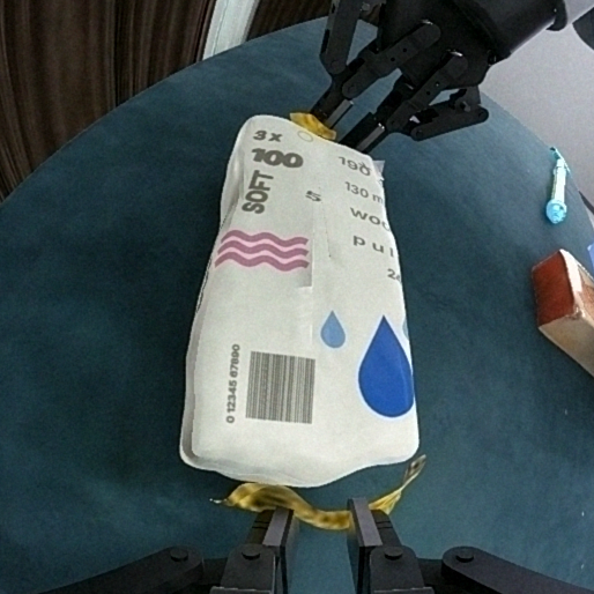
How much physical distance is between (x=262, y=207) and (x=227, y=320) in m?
0.057

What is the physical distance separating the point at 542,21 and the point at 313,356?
215 mm

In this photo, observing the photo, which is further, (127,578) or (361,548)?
(361,548)

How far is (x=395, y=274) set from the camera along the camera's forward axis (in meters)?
0.144

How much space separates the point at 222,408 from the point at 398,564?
68 mm

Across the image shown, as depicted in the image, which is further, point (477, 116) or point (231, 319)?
point (477, 116)

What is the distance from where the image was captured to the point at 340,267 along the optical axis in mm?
133

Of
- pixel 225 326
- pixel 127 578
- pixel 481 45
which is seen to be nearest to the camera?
pixel 127 578

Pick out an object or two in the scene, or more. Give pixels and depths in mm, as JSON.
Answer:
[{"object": "cracker box", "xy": [580, 306], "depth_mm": 214}]

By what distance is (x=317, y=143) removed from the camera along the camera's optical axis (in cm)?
17.2

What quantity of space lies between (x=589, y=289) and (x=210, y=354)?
1.180 ft

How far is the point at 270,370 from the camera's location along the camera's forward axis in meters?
0.106

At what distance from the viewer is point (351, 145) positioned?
20.1 centimetres

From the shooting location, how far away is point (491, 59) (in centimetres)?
14.1

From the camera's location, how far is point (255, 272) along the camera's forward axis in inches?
4.80

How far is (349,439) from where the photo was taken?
0.105 meters

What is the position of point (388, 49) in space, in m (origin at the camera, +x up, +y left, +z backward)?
(0.137, -0.046, -0.140)

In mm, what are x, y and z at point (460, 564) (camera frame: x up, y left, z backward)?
(-65, -39, -54)
